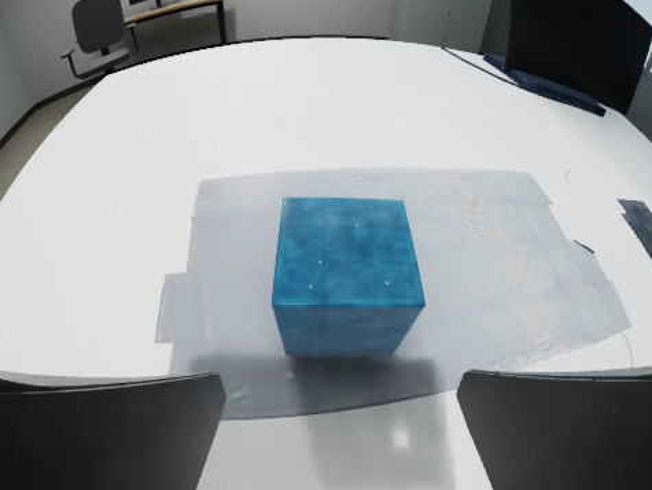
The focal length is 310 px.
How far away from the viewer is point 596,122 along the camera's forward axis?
1.499 feet

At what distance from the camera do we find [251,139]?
285 millimetres

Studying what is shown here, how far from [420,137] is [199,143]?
0.738 ft

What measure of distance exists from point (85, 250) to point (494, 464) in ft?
0.922

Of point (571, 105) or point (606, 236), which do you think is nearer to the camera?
point (606, 236)

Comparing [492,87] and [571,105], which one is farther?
[571,105]

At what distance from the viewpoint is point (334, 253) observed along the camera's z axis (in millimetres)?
124

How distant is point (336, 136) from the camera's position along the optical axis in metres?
0.289

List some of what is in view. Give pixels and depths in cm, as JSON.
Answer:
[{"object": "blue cube", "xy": [336, 287], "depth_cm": 11.4}]

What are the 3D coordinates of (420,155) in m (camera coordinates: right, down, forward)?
(0.089, -0.086, 0.276)

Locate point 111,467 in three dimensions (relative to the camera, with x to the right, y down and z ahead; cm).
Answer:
(-3.5, 3.4, 3.1)

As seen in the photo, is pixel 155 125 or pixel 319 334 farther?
pixel 155 125

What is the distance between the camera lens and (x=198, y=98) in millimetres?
359

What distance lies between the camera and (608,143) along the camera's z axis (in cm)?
39.5

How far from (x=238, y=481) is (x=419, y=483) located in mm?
88

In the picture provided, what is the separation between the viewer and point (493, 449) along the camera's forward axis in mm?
57

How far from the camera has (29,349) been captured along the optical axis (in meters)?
0.139

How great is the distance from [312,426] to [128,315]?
0.433 feet
